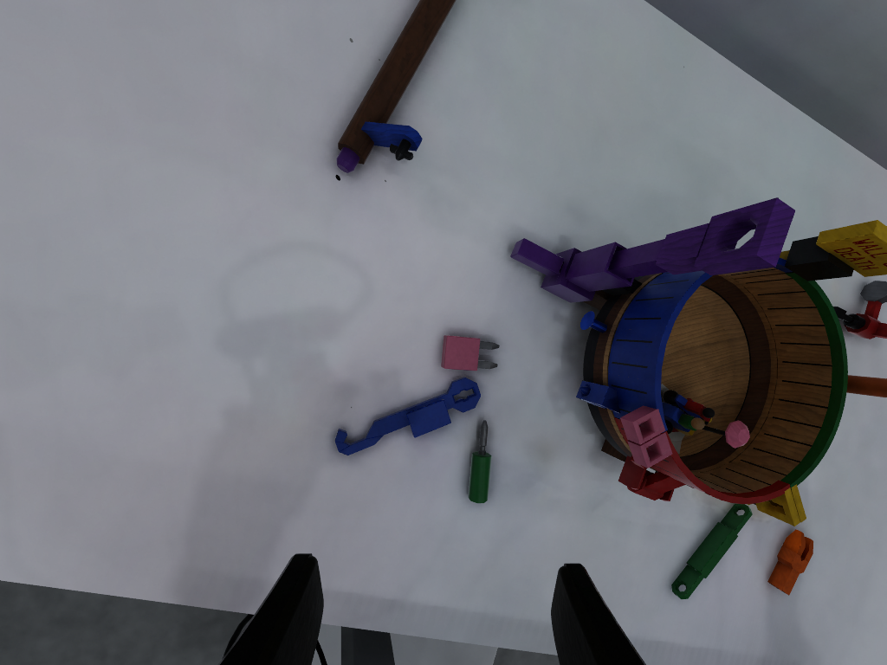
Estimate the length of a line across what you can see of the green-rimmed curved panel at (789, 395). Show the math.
Actual size ~ 17.1 cm
Edges: (787, 483), (792, 272)
Size in pixels = sqrt((792 - 787)**2 + (483 - 272)**2) = 211 px
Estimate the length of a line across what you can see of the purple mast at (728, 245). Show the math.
Actual size ~ 10.9 cm
Edges: (622, 277), (788, 228)
Size in pixels = sqrt((788 - 622)**2 + (277 - 228)**2) = 173 px
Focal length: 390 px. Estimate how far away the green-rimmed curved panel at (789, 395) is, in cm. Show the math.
Distance from the camera = focal length * actual size / size in pixels = 390 * 17.1 / 211 = 31.6 cm
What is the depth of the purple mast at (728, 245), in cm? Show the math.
Distance from the camera = focal length * actual size / size in pixels = 390 * 10.9 / 173 = 24.6 cm
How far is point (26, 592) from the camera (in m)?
0.896
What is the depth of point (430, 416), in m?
0.353
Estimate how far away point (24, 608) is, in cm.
89.5
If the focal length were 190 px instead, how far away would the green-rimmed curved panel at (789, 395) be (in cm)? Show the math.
Distance from the camera = focal length * actual size / size in pixels = 190 * 17.1 / 211 = 15.4 cm
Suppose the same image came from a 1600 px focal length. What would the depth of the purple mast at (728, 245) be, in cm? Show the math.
Distance from the camera = focal length * actual size / size in pixels = 1600 * 10.9 / 173 = 100.8 cm
